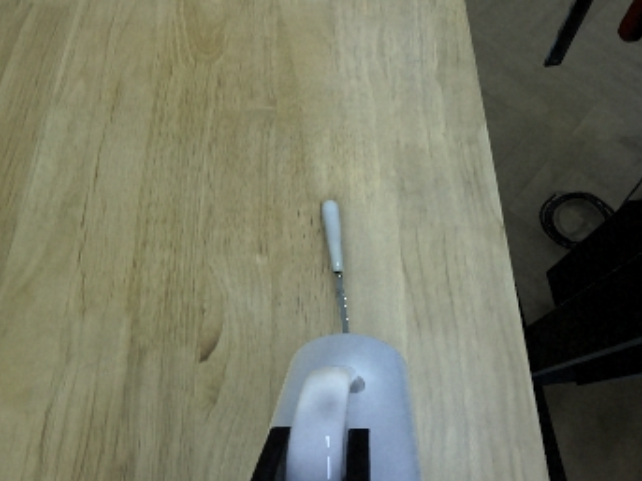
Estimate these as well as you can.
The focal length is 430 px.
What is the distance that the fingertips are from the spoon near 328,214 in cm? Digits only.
22.3

